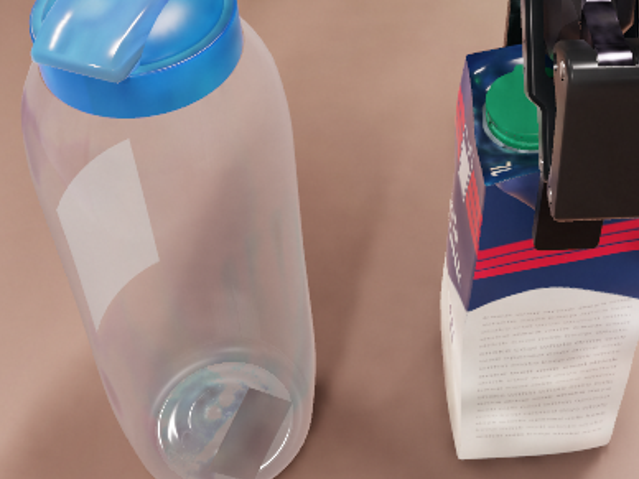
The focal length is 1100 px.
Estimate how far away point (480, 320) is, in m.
0.425
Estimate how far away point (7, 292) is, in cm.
55.5
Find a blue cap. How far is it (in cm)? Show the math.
Location: (144, 56)
Edges: (31, 49), (238, 14)
Apparent size = sqrt((238 - 31)^2 + (49 - 14)^2) = 210 px
True size: about 6.0 cm
Depth = focal length * true size / apparent size = 1100 * 6.0 / 210 = 31.4 cm
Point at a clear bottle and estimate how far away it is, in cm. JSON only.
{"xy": [152, 211], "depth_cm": 33.8}
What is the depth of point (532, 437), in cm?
48.8
